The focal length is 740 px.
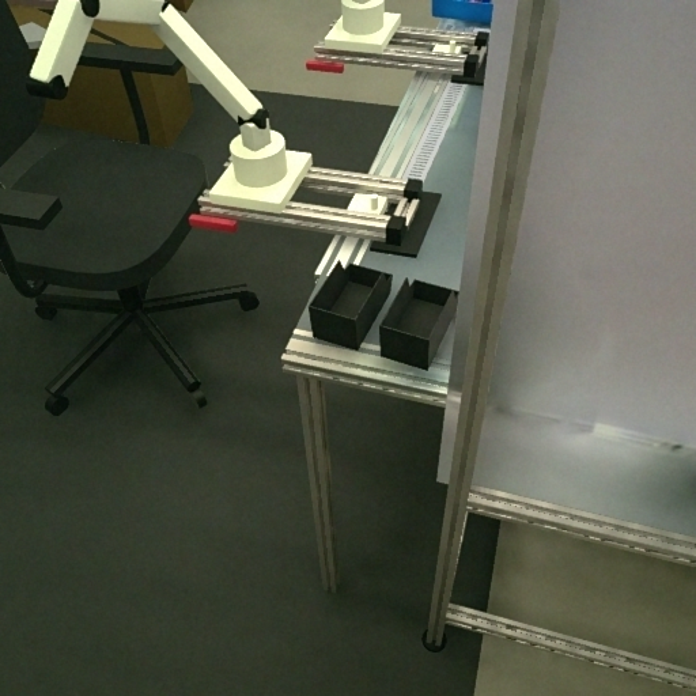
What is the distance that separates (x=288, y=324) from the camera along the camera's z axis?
2.10 metres

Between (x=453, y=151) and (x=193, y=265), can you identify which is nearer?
(x=453, y=151)

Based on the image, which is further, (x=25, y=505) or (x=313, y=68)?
(x=25, y=505)

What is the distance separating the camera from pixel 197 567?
1.62m

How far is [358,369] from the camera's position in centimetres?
99.8

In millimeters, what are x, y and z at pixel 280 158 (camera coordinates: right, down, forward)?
(-105, -295, 1146)

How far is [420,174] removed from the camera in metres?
1.27

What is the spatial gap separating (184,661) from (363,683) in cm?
36.4

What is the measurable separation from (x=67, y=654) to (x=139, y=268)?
2.660 feet

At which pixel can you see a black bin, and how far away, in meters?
[333, 322], 0.978 meters

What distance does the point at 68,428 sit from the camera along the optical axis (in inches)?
74.07

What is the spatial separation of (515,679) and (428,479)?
474 millimetres

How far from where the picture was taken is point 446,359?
99.4 cm

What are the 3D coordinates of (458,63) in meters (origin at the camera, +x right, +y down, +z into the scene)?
(0.219, -0.563, 1.454)

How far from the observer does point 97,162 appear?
6.021ft

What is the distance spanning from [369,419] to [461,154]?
780 mm

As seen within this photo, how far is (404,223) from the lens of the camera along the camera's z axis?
1130 millimetres

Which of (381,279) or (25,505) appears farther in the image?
(25,505)
